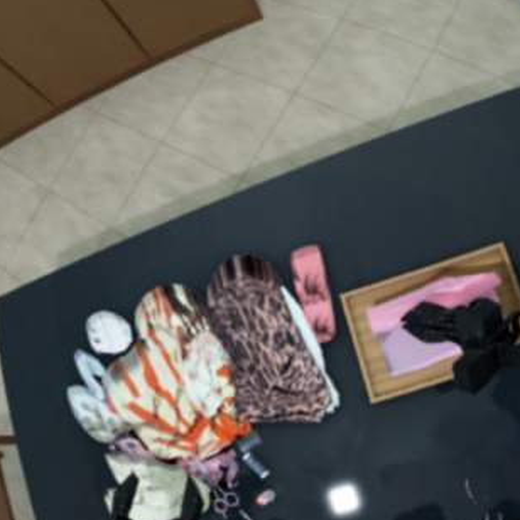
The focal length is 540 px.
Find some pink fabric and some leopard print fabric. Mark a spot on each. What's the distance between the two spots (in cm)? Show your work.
Pink fabric: pixel (308, 272), depth ≈ 108.1 cm
Leopard print fabric: pixel (274, 330), depth ≈ 104.6 cm
Difference across the image ≈ 12.9 cm
Depth difference = 108.1 - 104.6 = 3.5 cm
Total distance = sqrt(difference across the image^2 + depth difference^2) = sqrt(12.9^2 + 3.5^2) = 13.4 cm
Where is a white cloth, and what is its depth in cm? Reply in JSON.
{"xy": [92, 409], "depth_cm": 111.0}
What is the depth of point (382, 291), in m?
1.05
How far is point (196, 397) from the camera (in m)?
1.04
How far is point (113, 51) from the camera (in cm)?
201.3
